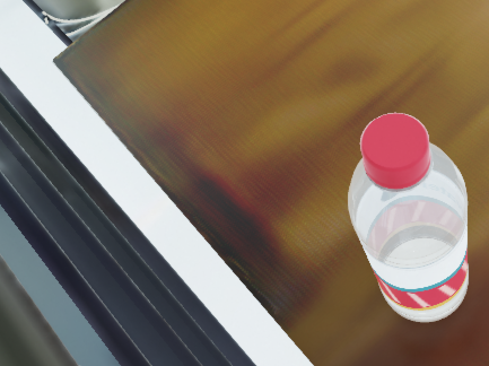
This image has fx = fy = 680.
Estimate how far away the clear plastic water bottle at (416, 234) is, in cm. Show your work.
True size ~ 5.7 cm
Edge pixels: (363, 247), (467, 223)
Size in pixels = sqrt((467 - 363)**2 + (247 - 223)**2) = 107 px
Depth = focal length * true size / size in pixels = 680 * 5.7 / 107 = 36.2 cm
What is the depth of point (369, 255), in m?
0.389
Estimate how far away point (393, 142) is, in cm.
30.5
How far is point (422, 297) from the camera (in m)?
0.428
